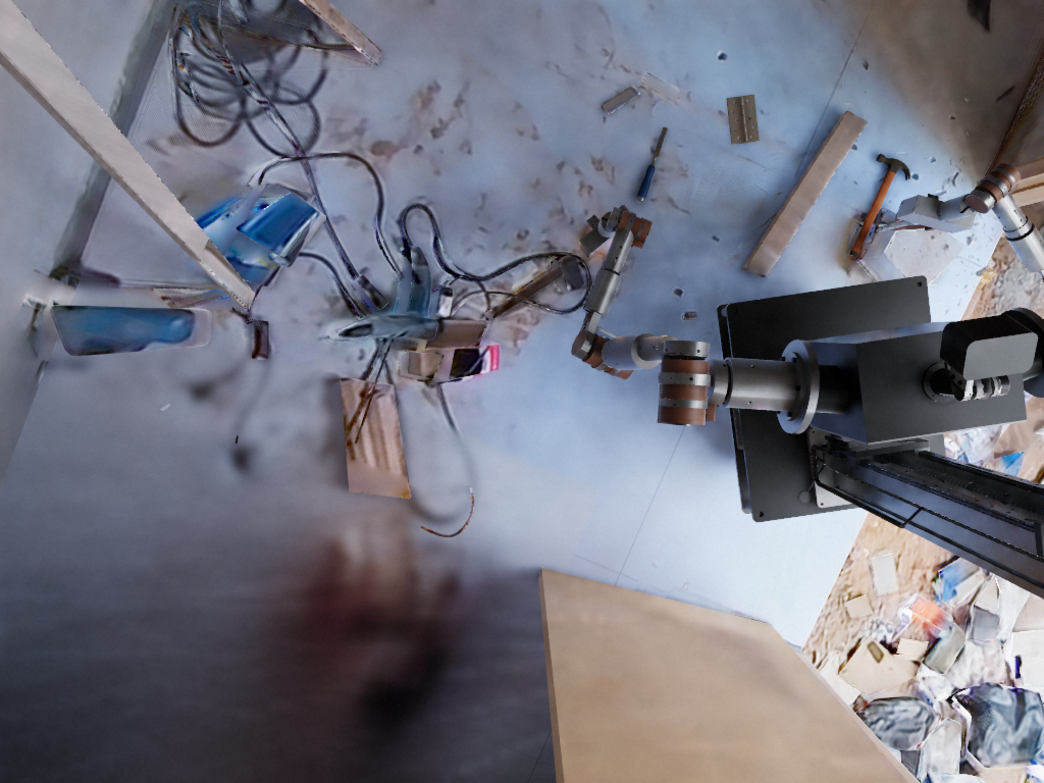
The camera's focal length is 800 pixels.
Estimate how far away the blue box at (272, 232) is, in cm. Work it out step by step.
Actual size ~ 17.8 cm
Endpoints: (248, 214), (299, 252)
Size in pixels = sqrt((299 - 248)**2 + (252 - 214)**2) = 64 px
Depth = focal length * actual size / size in pixels = 800 * 17.8 / 64 = 222.5 cm
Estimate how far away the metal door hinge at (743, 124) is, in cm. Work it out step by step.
Actual size ~ 12.3 cm
Endpoints: (740, 95), (745, 141)
Size in pixels = sqrt((745 - 740)**2 + (141 - 95)**2) = 46 px
Depth = focal length * actual size / size in pixels = 800 * 12.3 / 46 = 213.9 cm
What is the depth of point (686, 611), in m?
2.21
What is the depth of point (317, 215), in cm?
210.6
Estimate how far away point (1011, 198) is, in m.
1.72
